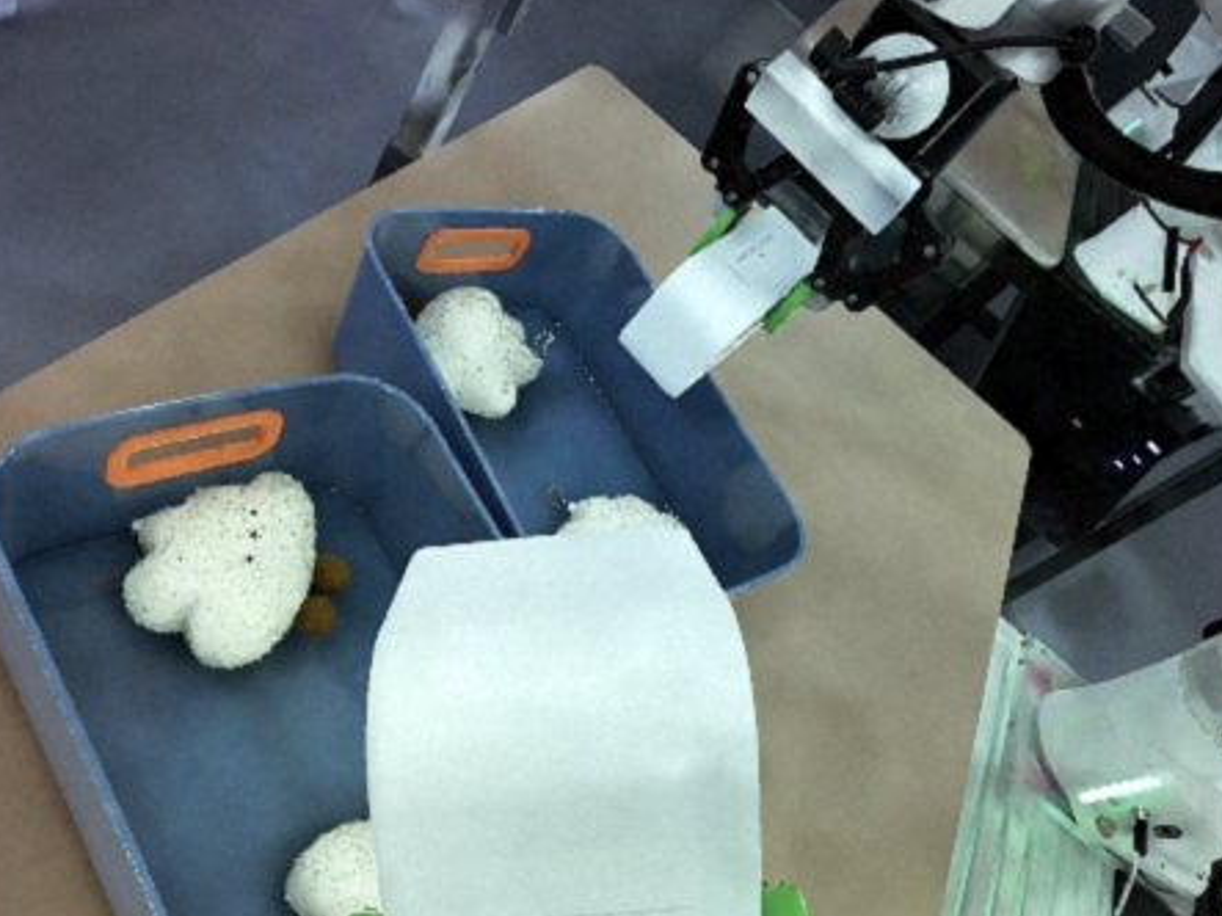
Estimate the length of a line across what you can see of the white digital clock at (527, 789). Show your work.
Actual size ≈ 4.6 cm
Endpoints: (367, 792), (758, 786)
Size in pixels = √((758 - 367)² + (792 - 786)²) = 391 px
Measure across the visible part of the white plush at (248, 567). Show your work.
Actual size ≈ 9.0 cm
Endpoints: (138, 623), (317, 533)
Size in pixels = √((317 - 138)² + (623 - 533)²) = 200 px
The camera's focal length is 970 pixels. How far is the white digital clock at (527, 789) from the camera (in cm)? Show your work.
Depth = focal length · actual size / size in pixels = 970 · 4.6 / 391 = 11.4 cm
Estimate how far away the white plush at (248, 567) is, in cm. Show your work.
Depth = focal length · actual size / size in pixels = 970 · 9.0 / 200 = 43.6 cm
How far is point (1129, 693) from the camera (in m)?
0.901
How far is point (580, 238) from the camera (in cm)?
66.1
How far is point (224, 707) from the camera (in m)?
0.441
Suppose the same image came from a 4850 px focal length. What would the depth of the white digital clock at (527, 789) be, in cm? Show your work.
Depth = focal length · actual size / size in pixels = 4850 · 4.6 / 391 = 57.1 cm
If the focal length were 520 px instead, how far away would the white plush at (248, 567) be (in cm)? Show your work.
Depth = focal length · actual size / size in pixels = 520 · 9.0 / 200 = 23.4 cm
